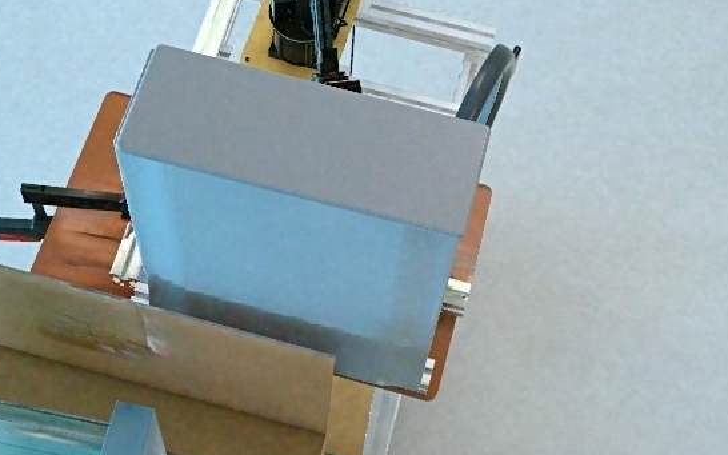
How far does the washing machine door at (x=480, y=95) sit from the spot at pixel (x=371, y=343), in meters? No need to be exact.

roughly 0.3 m

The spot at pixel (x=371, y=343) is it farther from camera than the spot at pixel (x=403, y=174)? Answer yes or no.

yes

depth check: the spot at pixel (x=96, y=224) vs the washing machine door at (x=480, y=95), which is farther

The spot at pixel (x=96, y=224) is the farther one.

